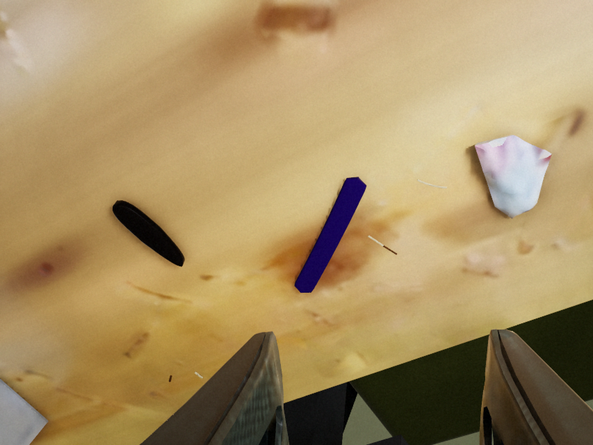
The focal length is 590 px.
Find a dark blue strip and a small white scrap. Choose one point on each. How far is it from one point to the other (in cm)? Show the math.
Dark blue strip: pixel (323, 256), depth ≈ 30.7 cm
Small white scrap: pixel (521, 185), depth ≈ 26.8 cm
Gap across the image ≈ 9.8 cm
Depth gap = 30.7 - 26.8 = 3.9 cm
Straight-line distance = √(gap across the image² + depth gap²) = √(9.8² + 3.9²) = 10.5 cm
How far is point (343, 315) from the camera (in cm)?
33.4
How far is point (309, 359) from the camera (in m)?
0.355
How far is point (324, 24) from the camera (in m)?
0.244
